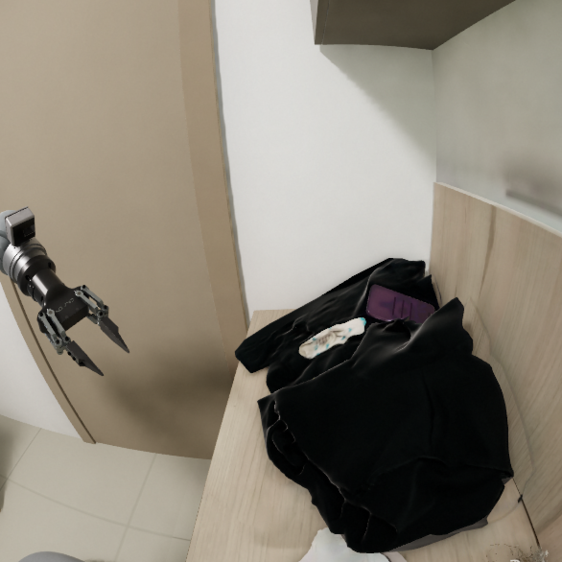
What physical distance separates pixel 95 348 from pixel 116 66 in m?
0.90

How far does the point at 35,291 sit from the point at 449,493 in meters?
0.59

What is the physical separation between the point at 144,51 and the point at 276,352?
0.79 metres

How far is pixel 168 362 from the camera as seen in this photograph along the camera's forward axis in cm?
96.8

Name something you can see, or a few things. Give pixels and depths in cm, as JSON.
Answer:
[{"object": "black garment", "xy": [416, 388], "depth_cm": 35.5}]

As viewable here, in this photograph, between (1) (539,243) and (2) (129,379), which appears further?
(2) (129,379)

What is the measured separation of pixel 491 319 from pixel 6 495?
6.499ft

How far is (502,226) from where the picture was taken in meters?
0.39

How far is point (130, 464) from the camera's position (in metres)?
1.16

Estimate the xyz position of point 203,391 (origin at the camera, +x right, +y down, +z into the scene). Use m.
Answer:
(-0.263, 0.374, 1.010)

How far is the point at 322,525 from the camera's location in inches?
12.63

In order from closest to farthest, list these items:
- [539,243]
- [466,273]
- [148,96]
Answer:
1. [539,243]
2. [466,273]
3. [148,96]

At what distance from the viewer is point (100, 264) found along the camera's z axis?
2.752 feet

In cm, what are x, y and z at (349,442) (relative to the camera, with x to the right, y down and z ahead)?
(8.5, 20.2, 35.6)

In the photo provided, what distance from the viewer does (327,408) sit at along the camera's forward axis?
42.6cm

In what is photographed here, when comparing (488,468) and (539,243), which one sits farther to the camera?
(539,243)

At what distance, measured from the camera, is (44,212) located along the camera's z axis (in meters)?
0.78

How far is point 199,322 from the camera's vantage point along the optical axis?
0.89 m
